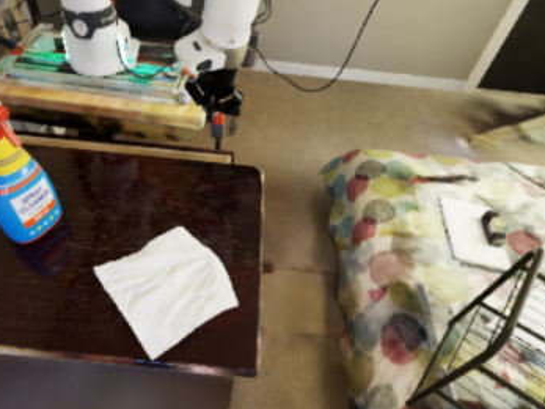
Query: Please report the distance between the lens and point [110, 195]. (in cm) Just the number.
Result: 75.5
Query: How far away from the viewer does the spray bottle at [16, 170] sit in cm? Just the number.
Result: 57.0
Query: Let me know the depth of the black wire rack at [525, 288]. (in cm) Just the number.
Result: 73.0
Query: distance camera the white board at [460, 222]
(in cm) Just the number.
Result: 139.1
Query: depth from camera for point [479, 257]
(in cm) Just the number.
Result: 128.7
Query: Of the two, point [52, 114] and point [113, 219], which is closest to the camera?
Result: point [113, 219]
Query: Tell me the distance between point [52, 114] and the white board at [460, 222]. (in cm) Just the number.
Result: 134.1
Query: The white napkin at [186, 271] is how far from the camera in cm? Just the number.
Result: 64.8
